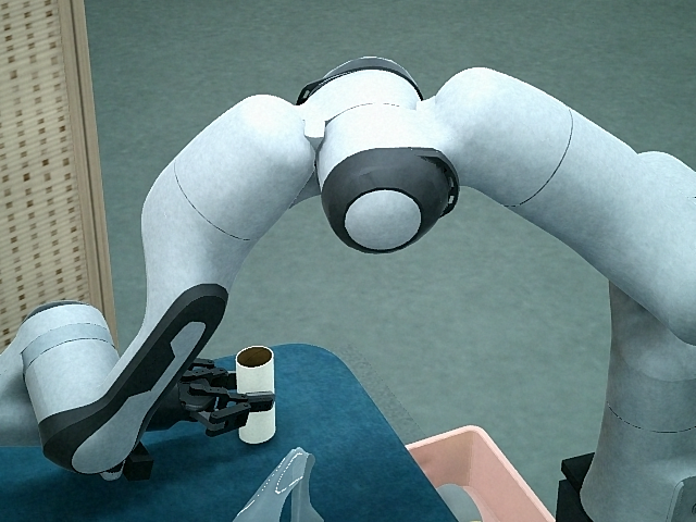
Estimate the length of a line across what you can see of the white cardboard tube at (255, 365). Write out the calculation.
Actual size: about 5.5 cm
Edge pixels: (255, 345), (255, 392)
Apparent size = 392 - 345 = 47 px
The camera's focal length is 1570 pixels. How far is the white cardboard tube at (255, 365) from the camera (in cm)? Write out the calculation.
Depth = focal length * actual size / apparent size = 1570 * 5.5 / 47 = 183.7 cm
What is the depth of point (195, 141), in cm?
143.9
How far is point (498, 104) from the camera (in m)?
1.391
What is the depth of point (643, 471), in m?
1.635
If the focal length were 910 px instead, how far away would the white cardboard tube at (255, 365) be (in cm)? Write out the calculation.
Depth = focal length * actual size / apparent size = 910 * 5.5 / 47 = 106.5 cm
